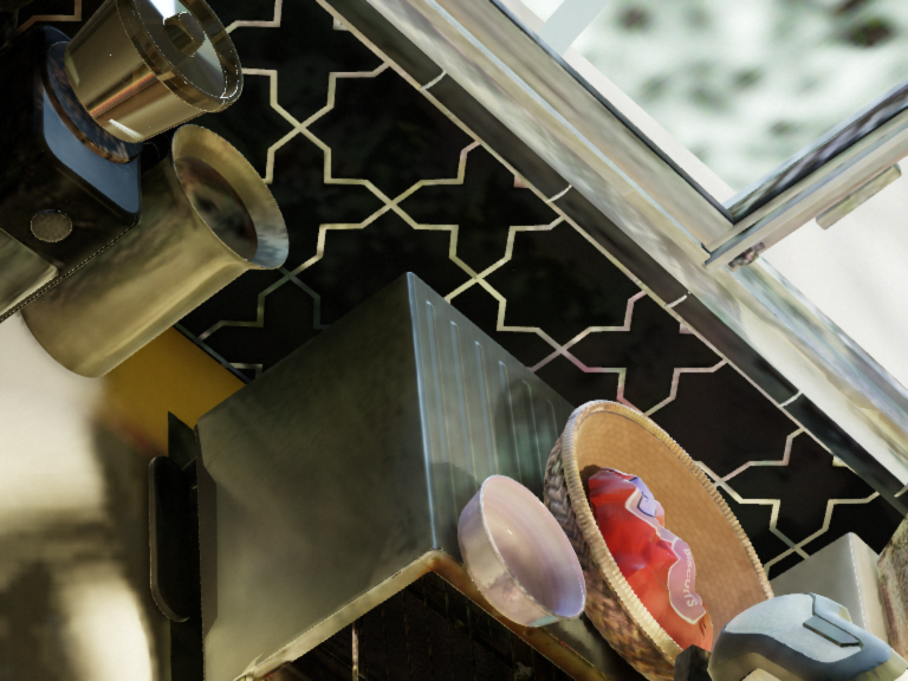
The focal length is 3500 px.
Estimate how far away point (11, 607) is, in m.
2.450
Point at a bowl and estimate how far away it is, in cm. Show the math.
Position in the image: (530, 564)
Endpoints: (476, 494), (560, 620)
Size in pixels = √((560 - 476)² + (620 - 494)²) = 151 px
Actual size ≈ 10.6 cm
Depth = focal length · actual size / size in pixels = 3500 · 10.6 / 151 = 245.7 cm
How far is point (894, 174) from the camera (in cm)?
288.9
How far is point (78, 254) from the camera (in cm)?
253.4
